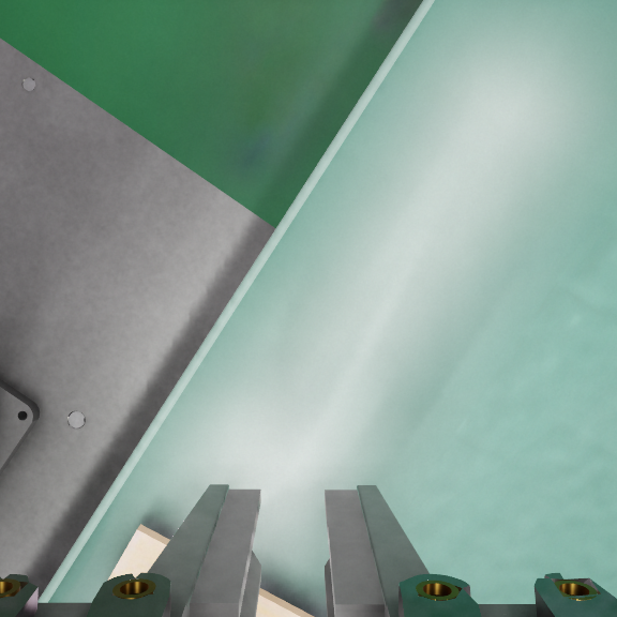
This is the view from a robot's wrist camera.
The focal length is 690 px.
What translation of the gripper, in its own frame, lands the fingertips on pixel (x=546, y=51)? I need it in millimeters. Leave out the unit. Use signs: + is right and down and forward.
[69, -121, 37]
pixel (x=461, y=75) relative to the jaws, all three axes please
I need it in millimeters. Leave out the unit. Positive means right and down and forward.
[46, -115, 37]
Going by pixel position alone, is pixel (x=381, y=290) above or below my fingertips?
above
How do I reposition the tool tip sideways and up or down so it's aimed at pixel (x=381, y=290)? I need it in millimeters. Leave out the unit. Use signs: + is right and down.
[24, -56]
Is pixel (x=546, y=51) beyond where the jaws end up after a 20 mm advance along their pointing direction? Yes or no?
yes
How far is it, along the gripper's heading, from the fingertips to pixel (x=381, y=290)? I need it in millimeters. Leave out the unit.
37
